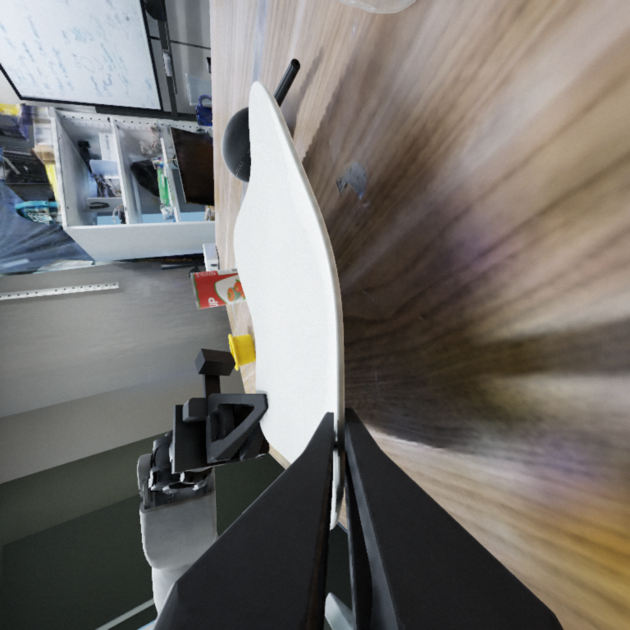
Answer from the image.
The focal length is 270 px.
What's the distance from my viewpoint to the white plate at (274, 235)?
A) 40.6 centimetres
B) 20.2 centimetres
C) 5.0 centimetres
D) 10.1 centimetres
B
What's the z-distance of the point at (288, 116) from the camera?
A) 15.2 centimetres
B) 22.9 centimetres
B
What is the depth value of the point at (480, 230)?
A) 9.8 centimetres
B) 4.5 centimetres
A
